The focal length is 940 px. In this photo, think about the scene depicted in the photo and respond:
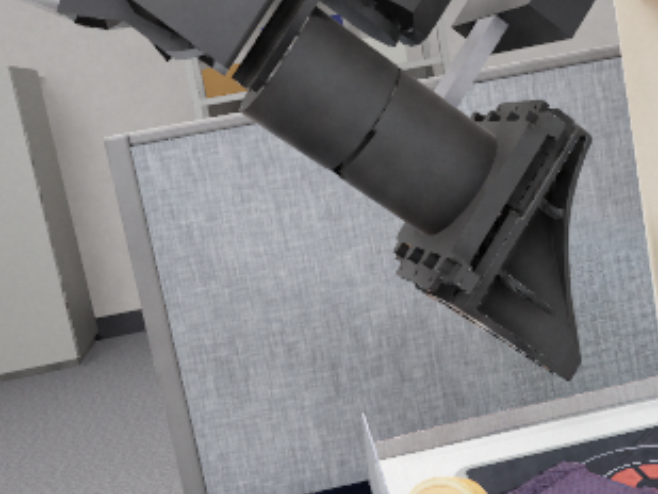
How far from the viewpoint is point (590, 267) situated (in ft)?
2.401

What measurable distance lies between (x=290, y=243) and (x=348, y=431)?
15.5 cm

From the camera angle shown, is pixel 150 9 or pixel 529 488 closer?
pixel 150 9

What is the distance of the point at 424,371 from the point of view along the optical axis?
73.5cm

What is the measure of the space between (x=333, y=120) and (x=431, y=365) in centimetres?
37.8

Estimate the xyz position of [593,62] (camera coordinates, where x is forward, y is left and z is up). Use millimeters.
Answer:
(708, -202, 141)

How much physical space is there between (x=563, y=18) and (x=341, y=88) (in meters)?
0.100

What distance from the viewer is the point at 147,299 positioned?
709mm

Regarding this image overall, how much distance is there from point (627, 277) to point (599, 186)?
0.254 ft

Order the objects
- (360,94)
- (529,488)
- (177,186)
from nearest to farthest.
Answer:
1. (360,94)
2. (529,488)
3. (177,186)

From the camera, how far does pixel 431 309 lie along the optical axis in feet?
2.389

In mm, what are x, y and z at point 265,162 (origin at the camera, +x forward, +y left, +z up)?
(702, 47, 62)

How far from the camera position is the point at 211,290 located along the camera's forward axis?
0.714 meters

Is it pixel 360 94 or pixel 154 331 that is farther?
pixel 154 331

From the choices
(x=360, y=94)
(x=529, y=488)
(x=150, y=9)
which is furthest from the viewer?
(x=529, y=488)

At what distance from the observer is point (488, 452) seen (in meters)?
0.635

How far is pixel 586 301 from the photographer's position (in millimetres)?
736

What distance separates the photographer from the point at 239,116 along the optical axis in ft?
2.276

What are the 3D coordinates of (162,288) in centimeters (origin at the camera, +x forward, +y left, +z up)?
(71.1, 12.3, -3.1)

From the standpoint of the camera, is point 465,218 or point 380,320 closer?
point 465,218

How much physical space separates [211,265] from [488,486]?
266mm

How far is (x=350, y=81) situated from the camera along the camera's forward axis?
39.3cm
